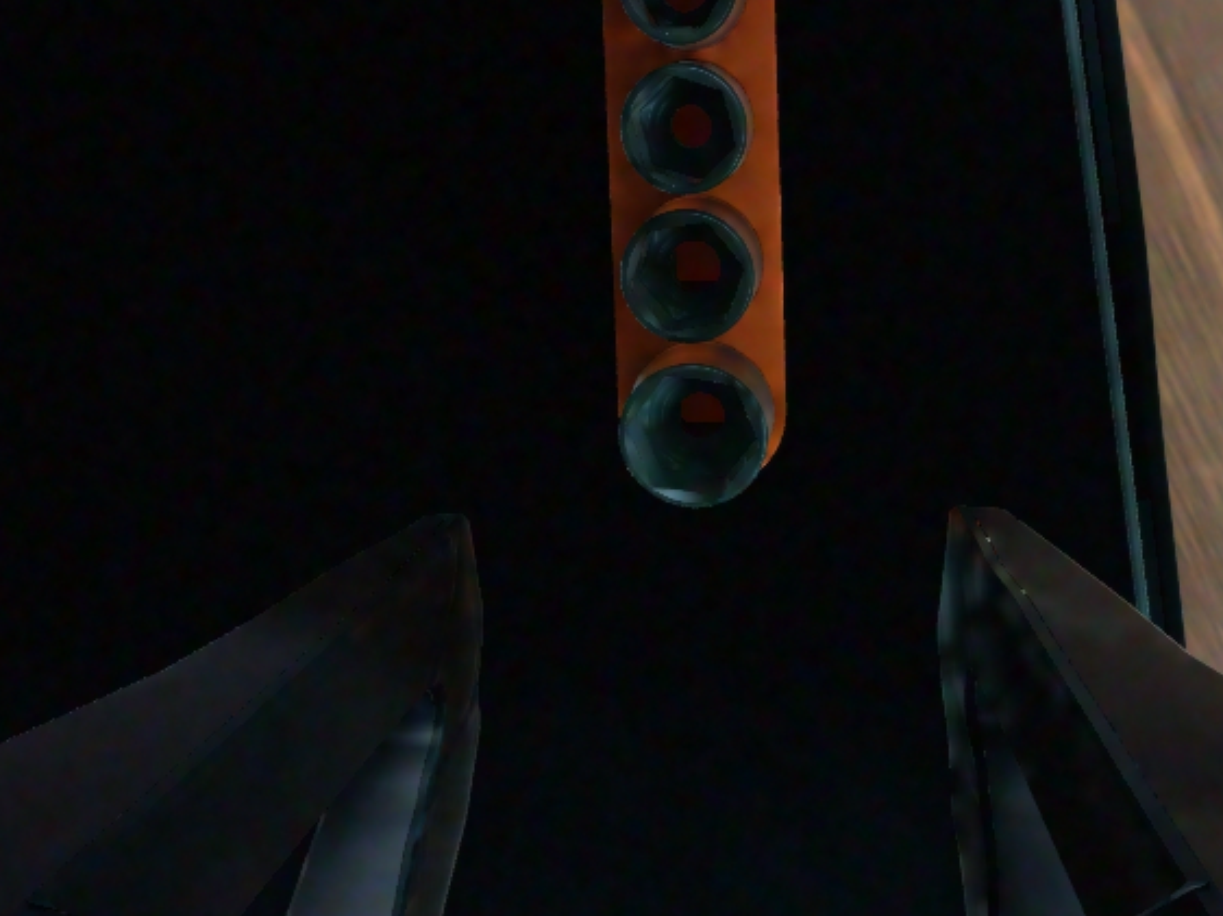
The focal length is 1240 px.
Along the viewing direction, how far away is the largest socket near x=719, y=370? 12.6 centimetres
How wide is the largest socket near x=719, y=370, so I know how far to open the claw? 1.5 centimetres
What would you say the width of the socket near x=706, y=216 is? 1.3 centimetres
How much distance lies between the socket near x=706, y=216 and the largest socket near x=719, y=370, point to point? 1.5 centimetres
